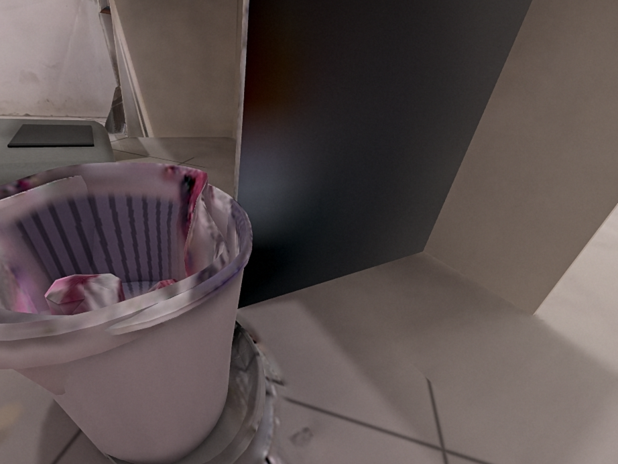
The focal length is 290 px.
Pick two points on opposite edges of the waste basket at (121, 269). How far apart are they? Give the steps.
Actual span: about 24.9 cm
Edge pixels: (61, 407), (103, 163)
Span in pixels = sqrt((103 - 61)^2 + (407 - 163)^2) = 248 px
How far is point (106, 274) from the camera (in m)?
0.312
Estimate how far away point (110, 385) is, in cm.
20.5
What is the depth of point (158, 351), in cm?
20.1
